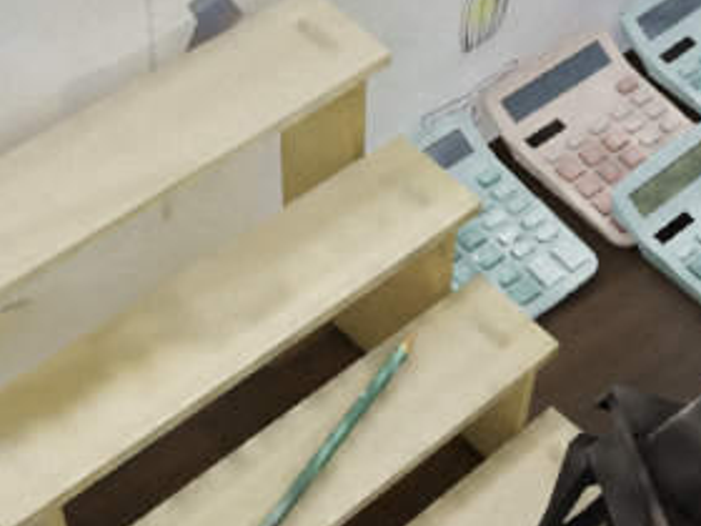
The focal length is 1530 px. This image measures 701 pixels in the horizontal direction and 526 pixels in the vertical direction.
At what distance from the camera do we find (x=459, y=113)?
108.8 centimetres

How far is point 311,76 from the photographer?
829 mm

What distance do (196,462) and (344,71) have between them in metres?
0.27

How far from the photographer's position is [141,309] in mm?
807

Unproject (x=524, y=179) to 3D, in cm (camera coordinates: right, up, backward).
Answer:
(12.4, 6.0, -109.9)

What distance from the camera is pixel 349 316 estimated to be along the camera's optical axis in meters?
1.00

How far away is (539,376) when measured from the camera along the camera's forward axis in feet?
3.27

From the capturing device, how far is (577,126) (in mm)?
1110

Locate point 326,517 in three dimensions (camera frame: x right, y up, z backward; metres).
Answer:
(-0.013, -0.132, -0.801)

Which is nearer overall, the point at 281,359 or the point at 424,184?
the point at 424,184

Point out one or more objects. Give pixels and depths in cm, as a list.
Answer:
- light wooden tiered shelf (6, 474): 74.7 cm
- pink calculator (559, 121): 111.2 cm
- teal green pencil (284, 512): 79.5 cm

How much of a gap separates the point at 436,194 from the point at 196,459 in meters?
0.24

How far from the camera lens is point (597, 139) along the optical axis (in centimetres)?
110.5

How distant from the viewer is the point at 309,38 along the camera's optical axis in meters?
0.85

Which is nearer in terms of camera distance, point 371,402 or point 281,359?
point 371,402

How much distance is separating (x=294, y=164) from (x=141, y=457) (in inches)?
7.98

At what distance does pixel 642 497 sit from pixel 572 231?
0.38 meters
